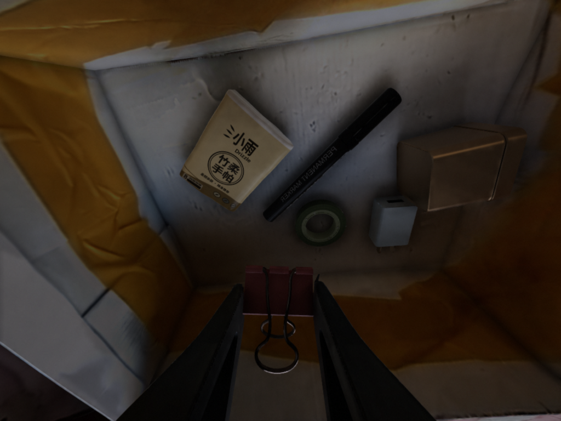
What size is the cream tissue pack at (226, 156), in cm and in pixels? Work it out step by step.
Physical size ≈ 7.5 cm
Edge pixels: (197, 189), (263, 116)
Size in the image = √((263 − 197)² + (189 − 116)²) = 98 px
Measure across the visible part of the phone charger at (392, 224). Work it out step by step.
Physical size ≈ 4.7 cm
Edge pixels: (389, 246), (396, 196)
Size in the image = √((396 − 389)² + (246 − 196)²) = 50 px
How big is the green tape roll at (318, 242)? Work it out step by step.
Physical size ≈ 4.8 cm
Edge pixels: (294, 223), (346, 223)
Size in the image = 346 − 294 = 52 px
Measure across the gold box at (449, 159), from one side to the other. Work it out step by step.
Physical size ≈ 5.7 cm
Edge pixels: (444, 129), (459, 205)
Size in the image = √((459 − 444)² + (205 − 129)²) = 77 px
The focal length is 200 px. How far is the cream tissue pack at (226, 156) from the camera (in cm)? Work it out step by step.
Distance = focal length × physical size ÷ size in the image = 200 × 7.5 ÷ 98 = 15.3 cm
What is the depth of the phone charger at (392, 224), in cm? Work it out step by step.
Distance = focal length × physical size ÷ size in the image = 200 × 4.7 ÷ 50 = 18.8 cm
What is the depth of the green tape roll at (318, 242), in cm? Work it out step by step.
Distance = focal length × physical size ÷ size in the image = 200 × 4.8 ÷ 52 = 18.5 cm
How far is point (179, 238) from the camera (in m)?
0.207
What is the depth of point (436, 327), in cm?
17.0
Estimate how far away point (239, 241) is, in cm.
21.1
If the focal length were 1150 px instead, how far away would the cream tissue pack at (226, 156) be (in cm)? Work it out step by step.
Distance = focal length × physical size ÷ size in the image = 1150 × 7.5 ÷ 98 = 88.0 cm
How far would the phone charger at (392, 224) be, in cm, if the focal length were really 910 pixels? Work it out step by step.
Distance = focal length × physical size ÷ size in the image = 910 × 4.7 ÷ 50 = 85.5 cm
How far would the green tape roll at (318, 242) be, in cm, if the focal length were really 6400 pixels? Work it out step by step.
Distance = focal length × physical size ÷ size in the image = 6400 × 4.8 ÷ 52 = 590.8 cm
